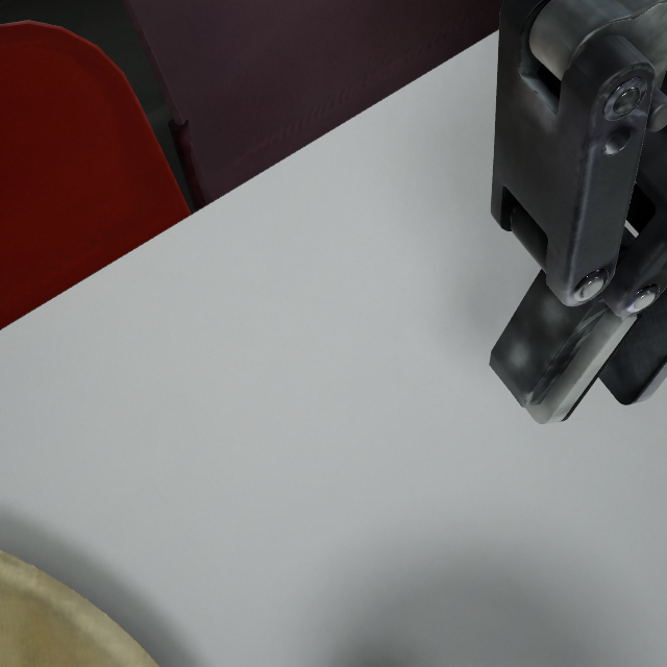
The distance from the camera to the point at (177, 599) comes out to 30.9 cm.
Checking the point at (324, 374) against the point at (91, 191), the farther from the camera turns out to be the point at (91, 191).
In camera coordinates, the point at (514, 540) has a depth of 30.7 cm.
The point at (501, 444) appears at a camera distance of 32.7 cm.
